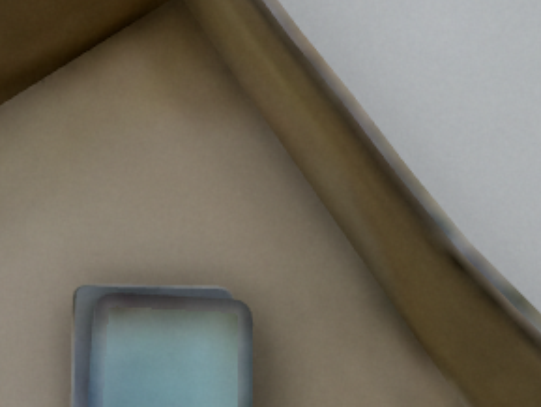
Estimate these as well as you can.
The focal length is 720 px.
Which of the surface at (62, 134) and the surface at (270, 6) is at the front, depth-wise? -> surface at (270, 6)
I'd like the distance from the camera to the surface at (10, 14). (in millimetres) Digits only. -> 193
i need the depth for the surface at (122, 15)
(in millimetres) Digits only. -> 225
